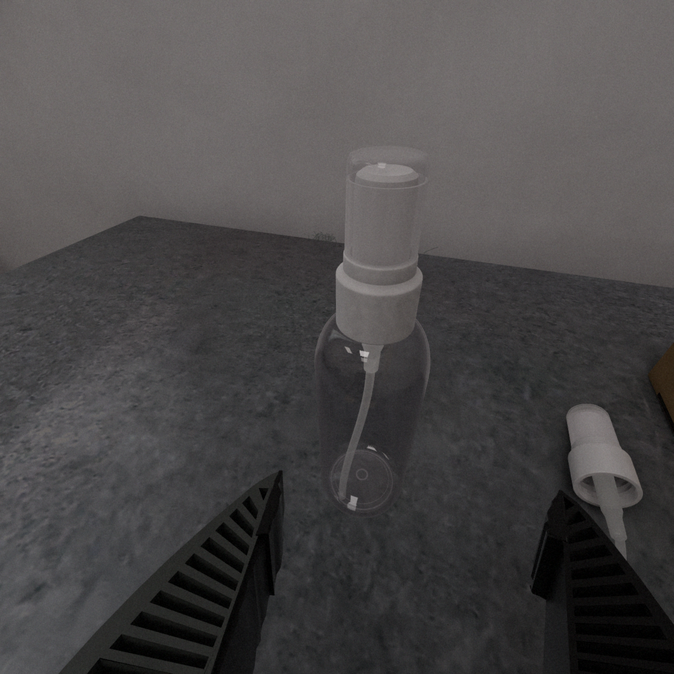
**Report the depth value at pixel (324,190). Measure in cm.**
34.5 centimetres

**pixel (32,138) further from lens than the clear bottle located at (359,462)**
yes

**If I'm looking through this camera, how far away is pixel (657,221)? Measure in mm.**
271 millimetres

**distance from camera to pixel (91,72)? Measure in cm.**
35.1 centimetres

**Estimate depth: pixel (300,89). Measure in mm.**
298 millimetres

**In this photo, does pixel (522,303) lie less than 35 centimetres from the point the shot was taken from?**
yes

